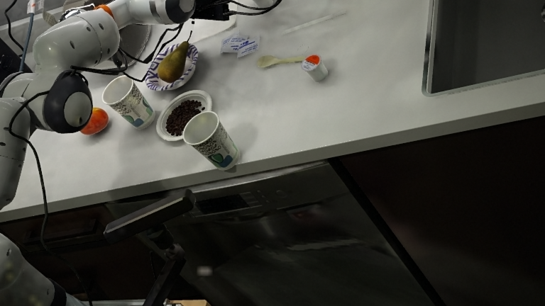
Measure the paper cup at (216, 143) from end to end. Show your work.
True size ≈ 13.5 cm
Endpoints: (191, 118), (236, 163)
Size in pixels = √((236 - 191)² + (163 - 118)²) = 64 px
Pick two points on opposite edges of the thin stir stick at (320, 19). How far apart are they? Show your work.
True size ≈ 16.4 cm
Endpoints: (281, 33), (345, 11)
Size in pixels = √((345 - 281)² + (33 - 11)²) = 68 px
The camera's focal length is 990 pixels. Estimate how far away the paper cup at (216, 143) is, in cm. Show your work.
Distance from the camera = focal length × true size / size in pixels = 990 × 13.5 / 64 = 208.8 cm
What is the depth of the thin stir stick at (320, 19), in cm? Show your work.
Distance from the camera = focal length × true size / size in pixels = 990 × 16.4 / 68 = 238.8 cm
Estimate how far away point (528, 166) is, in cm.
200.0
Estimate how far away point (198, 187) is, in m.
2.23
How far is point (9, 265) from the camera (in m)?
1.80
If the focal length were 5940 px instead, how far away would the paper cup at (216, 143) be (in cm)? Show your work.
Distance from the camera = focal length × true size / size in pixels = 5940 × 13.5 / 64 = 1253.0 cm
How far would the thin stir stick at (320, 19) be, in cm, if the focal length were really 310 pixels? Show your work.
Distance from the camera = focal length × true size / size in pixels = 310 × 16.4 / 68 = 74.8 cm
